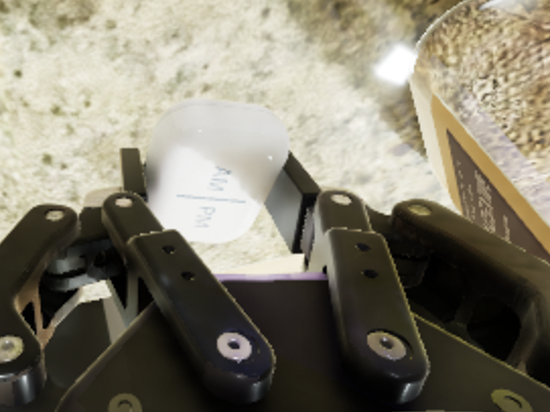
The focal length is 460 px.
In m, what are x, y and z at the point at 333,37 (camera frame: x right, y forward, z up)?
(0.020, 0.228, 0.078)

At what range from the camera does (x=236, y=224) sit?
0.17 metres

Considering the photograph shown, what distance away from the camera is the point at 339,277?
0.329 feet

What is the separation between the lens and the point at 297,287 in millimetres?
105

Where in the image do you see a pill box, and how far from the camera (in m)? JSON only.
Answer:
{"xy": [224, 195], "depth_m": 0.156}

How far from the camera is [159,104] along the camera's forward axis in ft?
0.74

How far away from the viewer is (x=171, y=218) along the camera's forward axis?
0.16 m

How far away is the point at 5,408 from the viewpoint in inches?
2.73

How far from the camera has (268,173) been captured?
0.15 meters

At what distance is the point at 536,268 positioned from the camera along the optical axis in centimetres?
12.2
